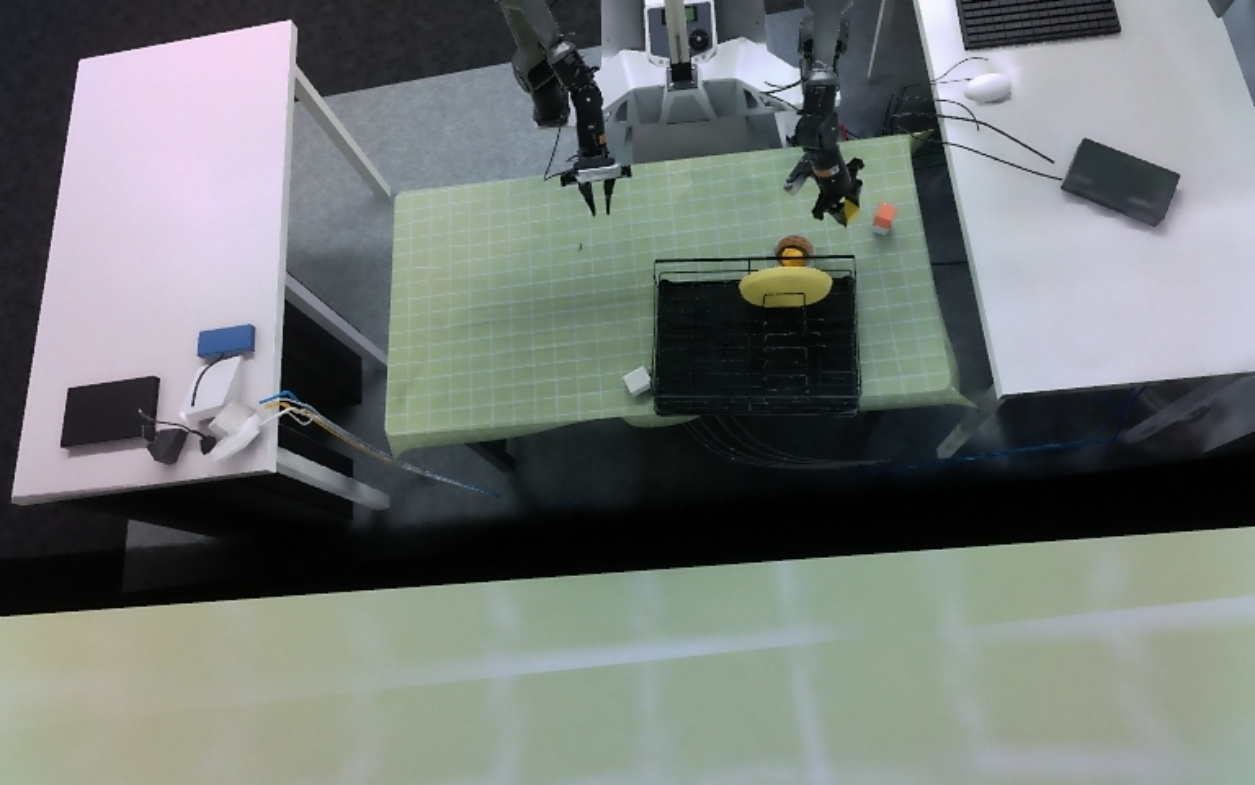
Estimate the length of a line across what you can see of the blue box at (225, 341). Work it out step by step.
Real size ≈ 13.2 cm
Opposite edges: (197, 345), (254, 337)
Size in pixels = √((254 - 197)² + (345 - 337)²) = 58 px
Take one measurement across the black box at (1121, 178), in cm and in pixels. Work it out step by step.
Real size ≈ 11.6 cm
Opposite edges: (1109, 209), (1131, 155)
Size in pixels = √((1131 - 1109)² + (209 - 155)²) = 58 px
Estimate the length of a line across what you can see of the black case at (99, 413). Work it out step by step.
Real size ≈ 21.6 cm
Opposite edges: (63, 419), (156, 405)
Size in pixels = √((156 - 63)² + (419 - 405)²) = 94 px
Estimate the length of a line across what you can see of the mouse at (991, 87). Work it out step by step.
Real size ≈ 9.6 cm
Opposite edges: (964, 87), (1011, 87)
Size in pixels = 1011 - 964 = 47 px
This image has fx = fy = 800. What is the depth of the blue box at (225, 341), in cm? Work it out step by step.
Depth = focal length × real size / size in pixels = 800 × 13.2 / 58 = 182.1 cm
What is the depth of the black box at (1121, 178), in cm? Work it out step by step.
Depth = focal length × real size / size in pixels = 800 × 11.6 / 58 = 160.0 cm
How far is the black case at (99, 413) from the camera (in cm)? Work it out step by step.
Depth = focal length × real size / size in pixels = 800 × 21.6 / 94 = 183.8 cm
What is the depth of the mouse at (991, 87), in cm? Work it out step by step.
Depth = focal length × real size / size in pixels = 800 × 9.6 / 47 = 163.4 cm
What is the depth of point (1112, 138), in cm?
164.4
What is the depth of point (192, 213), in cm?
192.6
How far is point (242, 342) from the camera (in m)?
1.769
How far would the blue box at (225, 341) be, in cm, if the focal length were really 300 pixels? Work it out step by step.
Depth = focal length × real size / size in pixels = 300 × 13.2 / 58 = 68.3 cm
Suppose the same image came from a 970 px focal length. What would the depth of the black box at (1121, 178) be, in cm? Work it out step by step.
Depth = focal length × real size / size in pixels = 970 × 11.6 / 58 = 194.0 cm
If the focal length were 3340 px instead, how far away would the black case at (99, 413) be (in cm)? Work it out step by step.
Depth = focal length × real size / size in pixels = 3340 × 21.6 / 94 = 767.5 cm
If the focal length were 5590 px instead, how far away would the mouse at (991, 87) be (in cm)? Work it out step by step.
Depth = focal length × real size / size in pixels = 5590 × 9.6 / 47 = 1141.8 cm
